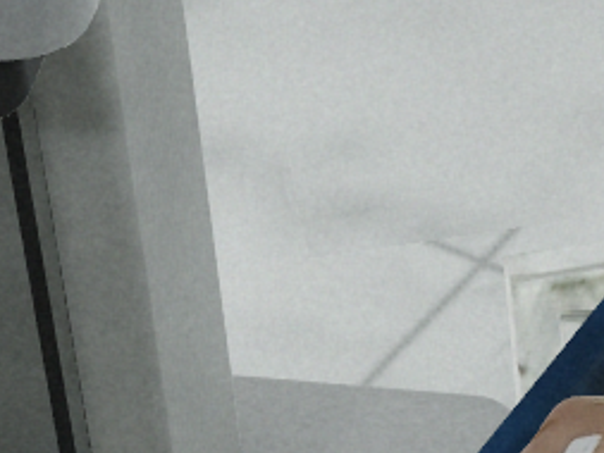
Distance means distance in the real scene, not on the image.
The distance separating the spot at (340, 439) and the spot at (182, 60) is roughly 0.46 metres.
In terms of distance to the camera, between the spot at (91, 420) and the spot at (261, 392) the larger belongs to the spot at (261, 392).
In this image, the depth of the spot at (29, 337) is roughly 2.17 metres.
